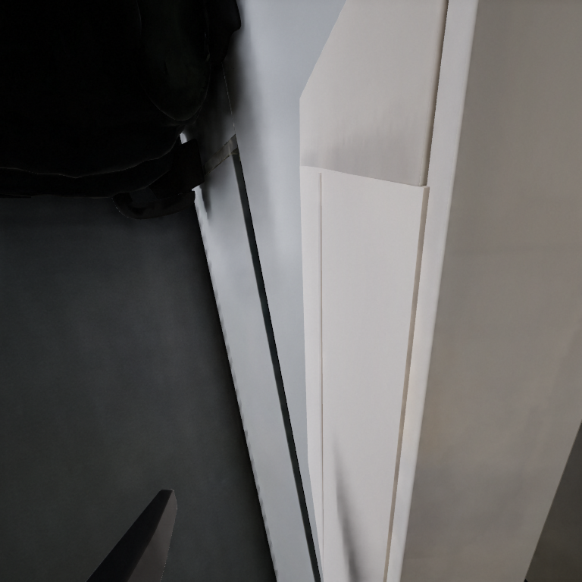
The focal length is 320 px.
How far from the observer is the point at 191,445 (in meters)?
0.488

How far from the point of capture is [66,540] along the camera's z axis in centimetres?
41.0

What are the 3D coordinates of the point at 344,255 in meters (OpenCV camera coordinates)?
(0.014, -0.009, 0.087)

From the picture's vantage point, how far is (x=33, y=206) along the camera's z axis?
14.89 inches

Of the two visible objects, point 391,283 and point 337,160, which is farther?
point 337,160

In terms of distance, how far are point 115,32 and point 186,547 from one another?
62.9cm

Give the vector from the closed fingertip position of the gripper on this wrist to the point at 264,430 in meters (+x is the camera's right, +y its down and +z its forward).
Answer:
(-0.039, 0.120, 0.333)

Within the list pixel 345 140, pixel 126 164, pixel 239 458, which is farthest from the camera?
pixel 239 458

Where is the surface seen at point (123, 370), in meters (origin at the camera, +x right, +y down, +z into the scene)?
(-0.224, 0.106, 0.436)

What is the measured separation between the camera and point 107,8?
225mm

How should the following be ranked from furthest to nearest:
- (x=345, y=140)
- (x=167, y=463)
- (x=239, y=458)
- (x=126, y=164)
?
(x=239, y=458) > (x=167, y=463) > (x=126, y=164) > (x=345, y=140)

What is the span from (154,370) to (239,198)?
10.82 inches

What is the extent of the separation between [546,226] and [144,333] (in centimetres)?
47.4

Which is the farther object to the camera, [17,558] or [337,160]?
[17,558]

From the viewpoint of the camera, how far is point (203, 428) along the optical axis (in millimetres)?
497

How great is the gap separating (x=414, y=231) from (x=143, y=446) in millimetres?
517

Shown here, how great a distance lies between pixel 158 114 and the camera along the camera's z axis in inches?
11.66

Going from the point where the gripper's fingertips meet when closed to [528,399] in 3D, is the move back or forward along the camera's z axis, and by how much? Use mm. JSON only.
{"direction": "back", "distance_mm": 61}

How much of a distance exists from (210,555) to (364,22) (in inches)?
26.13

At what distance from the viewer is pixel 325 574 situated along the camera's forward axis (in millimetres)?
192

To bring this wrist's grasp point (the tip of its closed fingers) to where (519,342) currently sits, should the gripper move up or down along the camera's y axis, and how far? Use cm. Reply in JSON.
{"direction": "up", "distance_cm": 6.3}

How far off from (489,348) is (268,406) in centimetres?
39.5

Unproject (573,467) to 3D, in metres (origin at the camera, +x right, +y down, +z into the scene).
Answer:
(0.116, 0.072, 0.134)

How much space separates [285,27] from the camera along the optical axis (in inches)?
8.61

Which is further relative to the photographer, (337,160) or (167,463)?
(167,463)

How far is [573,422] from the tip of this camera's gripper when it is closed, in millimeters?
87

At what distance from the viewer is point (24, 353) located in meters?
0.380
